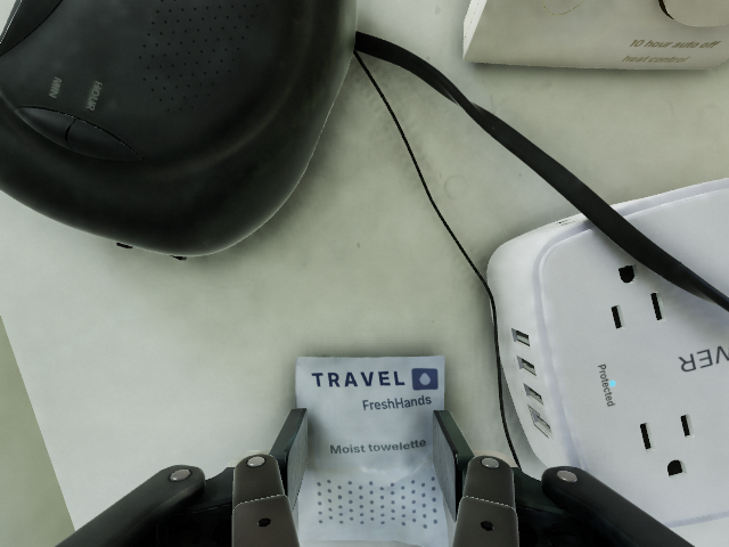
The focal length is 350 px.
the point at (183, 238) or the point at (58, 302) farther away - The point at (58, 302).
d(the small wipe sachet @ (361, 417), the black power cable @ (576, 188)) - 11.0 cm.
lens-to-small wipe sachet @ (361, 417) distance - 13.9 cm.
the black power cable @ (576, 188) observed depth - 10.3 cm.
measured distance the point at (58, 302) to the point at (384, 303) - 13.6 cm.
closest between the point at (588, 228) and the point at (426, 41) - The point at (588, 228).
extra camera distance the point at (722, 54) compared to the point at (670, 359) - 2.9 cm.
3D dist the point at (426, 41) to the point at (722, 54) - 11.4 cm.
